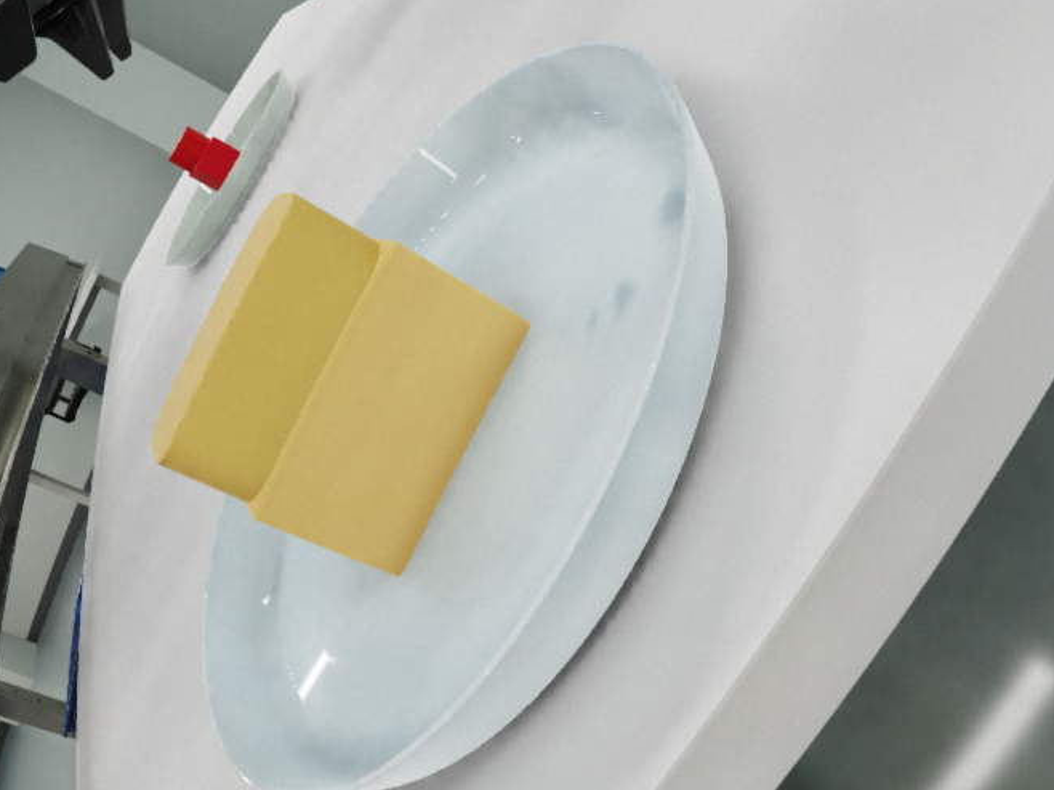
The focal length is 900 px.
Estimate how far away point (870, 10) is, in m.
0.153
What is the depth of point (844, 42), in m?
0.155
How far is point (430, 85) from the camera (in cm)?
34.8
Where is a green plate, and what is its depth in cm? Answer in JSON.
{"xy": [185, 253], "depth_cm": 61.0}
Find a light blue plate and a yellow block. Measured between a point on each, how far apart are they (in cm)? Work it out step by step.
Light blue plate: at (620, 298), depth ~ 16.8 cm
Yellow block: at (393, 374), depth ~ 17.6 cm
Gap across the image ~ 4.7 cm
Depth gap = 17.6 - 16.8 = 0.8 cm
Straight-line distance = sqrt(gap across the image**2 + depth gap**2) = sqrt(4.7**2 + 0.8**2) = 4.8 cm
